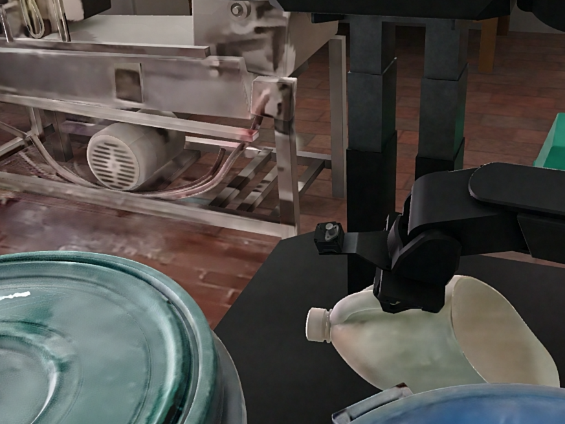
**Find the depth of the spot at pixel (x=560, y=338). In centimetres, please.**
about 114 centimetres

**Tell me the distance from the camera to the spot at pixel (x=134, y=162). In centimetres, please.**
about 191 centimetres

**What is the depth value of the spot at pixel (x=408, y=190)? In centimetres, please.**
about 211 centimetres

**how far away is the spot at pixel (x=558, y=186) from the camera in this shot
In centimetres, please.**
about 58 centimetres

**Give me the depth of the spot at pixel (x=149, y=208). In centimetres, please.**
about 187 centimetres

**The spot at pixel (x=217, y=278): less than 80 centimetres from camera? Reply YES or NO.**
NO

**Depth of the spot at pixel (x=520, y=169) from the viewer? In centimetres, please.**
about 61 centimetres

